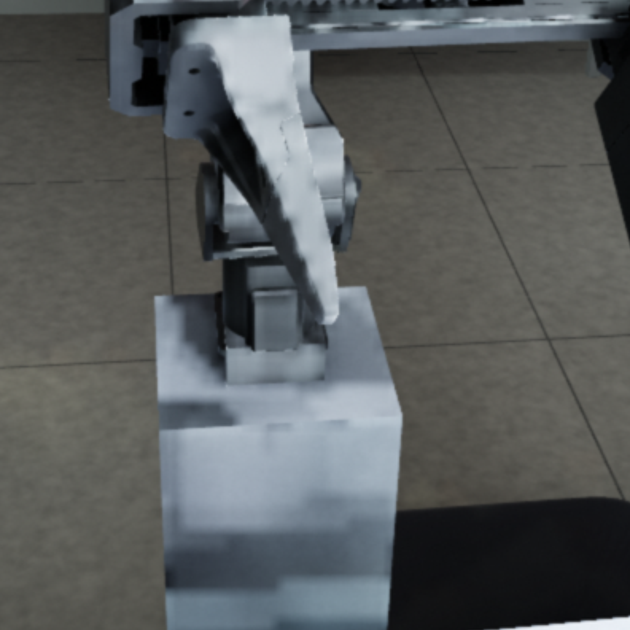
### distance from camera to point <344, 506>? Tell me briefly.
It's about 0.81 meters away.

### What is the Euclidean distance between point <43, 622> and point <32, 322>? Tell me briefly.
Around 0.65 meters, point to point.

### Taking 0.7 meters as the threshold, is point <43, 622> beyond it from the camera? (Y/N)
Y

